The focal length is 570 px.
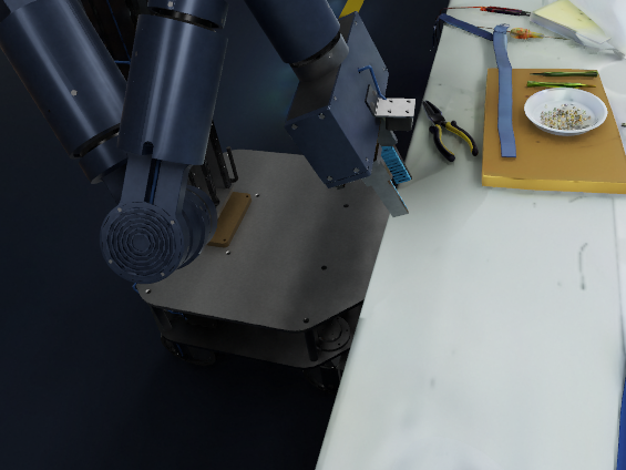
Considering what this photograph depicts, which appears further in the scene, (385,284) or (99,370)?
(99,370)

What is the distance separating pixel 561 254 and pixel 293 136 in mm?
415

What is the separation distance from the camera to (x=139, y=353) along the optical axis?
1.61m

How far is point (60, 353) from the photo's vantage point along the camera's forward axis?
1.64 m

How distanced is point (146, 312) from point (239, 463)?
0.58 metres

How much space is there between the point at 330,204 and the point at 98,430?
2.754 ft

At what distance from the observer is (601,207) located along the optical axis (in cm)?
74.4

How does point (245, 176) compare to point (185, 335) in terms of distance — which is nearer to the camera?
point (185, 335)

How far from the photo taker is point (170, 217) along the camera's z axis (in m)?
0.47

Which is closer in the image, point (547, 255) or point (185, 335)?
point (547, 255)

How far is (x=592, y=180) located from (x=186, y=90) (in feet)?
1.86

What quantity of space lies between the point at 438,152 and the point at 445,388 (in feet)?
1.29

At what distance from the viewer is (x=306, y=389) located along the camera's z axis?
58.03 inches

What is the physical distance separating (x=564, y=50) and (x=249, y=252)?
2.455ft

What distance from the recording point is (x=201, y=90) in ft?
1.46

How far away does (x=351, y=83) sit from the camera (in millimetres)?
483

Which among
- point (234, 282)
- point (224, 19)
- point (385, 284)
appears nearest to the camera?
point (224, 19)

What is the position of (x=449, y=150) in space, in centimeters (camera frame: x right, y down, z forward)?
(20.7, -12.9, 85.9)

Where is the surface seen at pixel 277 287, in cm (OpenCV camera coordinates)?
(-7.6, 11.2, 120.3)

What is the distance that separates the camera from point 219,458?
137.5cm

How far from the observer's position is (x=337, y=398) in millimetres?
602

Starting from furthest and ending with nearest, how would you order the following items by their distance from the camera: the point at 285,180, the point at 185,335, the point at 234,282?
the point at 285,180, the point at 185,335, the point at 234,282

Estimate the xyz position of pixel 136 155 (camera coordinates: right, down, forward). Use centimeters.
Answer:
(-14.6, -6.6, 46.8)
